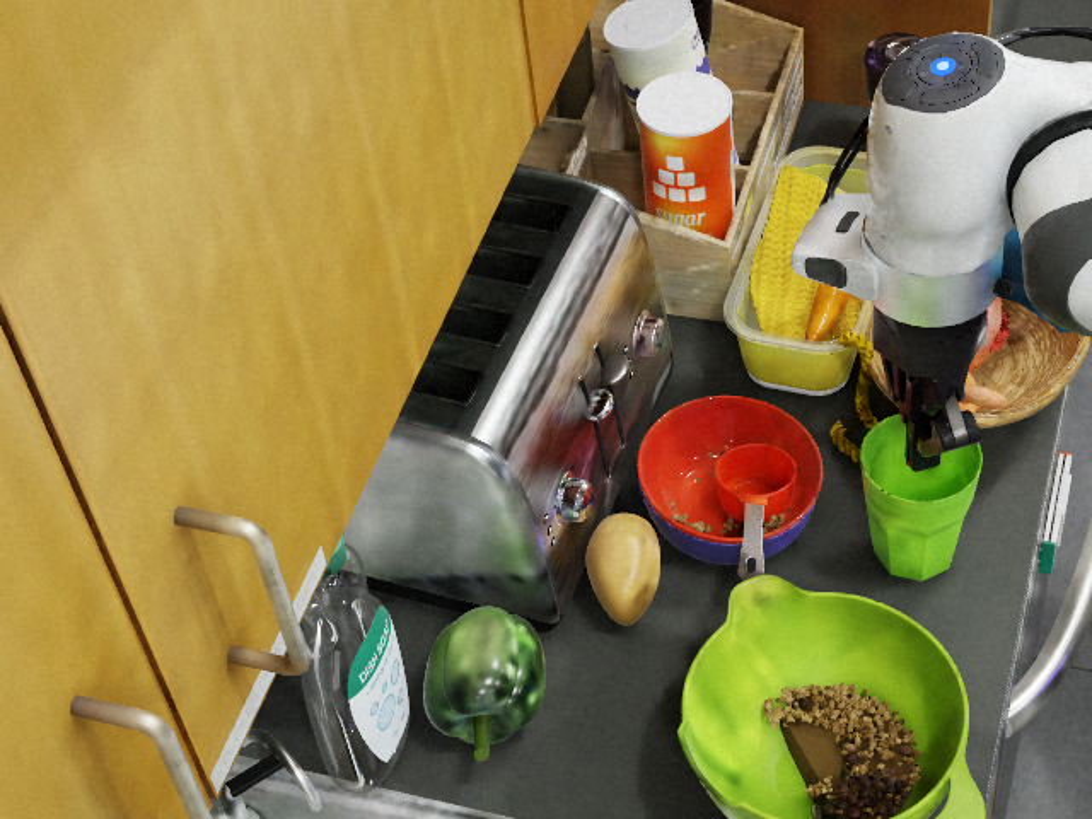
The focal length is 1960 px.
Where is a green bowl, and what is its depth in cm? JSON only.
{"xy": [758, 734], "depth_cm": 137.0}
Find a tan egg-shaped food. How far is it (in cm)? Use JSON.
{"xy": [628, 565], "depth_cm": 141.8}
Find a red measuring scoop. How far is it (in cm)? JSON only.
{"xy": [739, 471], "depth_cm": 151.2}
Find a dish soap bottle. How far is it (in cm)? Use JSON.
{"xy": [347, 693], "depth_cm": 129.2}
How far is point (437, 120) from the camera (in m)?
0.970
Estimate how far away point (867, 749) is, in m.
1.334
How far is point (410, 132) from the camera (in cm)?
93.7
